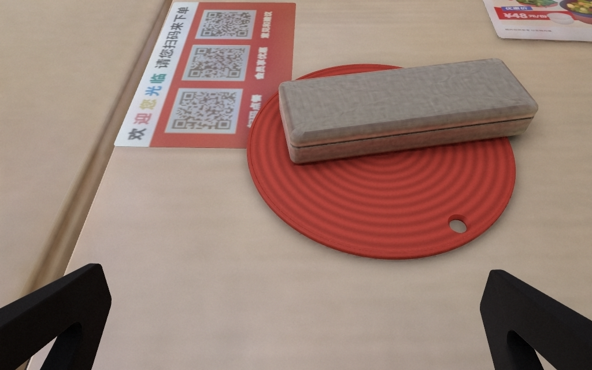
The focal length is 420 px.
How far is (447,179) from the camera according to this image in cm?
26.7

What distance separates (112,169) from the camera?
0.28m

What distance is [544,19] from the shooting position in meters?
0.39

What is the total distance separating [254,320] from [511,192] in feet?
0.57

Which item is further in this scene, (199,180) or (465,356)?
(199,180)

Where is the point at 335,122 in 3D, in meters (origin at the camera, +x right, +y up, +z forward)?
(0.025, 0.039, 0.263)

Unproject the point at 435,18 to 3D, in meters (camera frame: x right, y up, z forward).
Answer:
(0.131, 0.156, 0.397)

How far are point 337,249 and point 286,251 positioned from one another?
1.14 inches

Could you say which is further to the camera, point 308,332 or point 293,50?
point 293,50

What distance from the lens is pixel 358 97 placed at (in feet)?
0.91

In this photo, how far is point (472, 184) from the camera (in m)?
0.27

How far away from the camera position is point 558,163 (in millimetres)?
280

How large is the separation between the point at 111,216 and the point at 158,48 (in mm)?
178

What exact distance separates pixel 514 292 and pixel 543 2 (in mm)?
421

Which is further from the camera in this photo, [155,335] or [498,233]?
[498,233]

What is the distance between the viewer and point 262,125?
300 millimetres

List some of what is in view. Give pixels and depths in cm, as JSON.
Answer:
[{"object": "grey glasses case", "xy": [411, 102], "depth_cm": 27.4}, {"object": "red qr code sticker", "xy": [242, 52], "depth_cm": 36.4}]

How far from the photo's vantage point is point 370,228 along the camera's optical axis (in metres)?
0.24
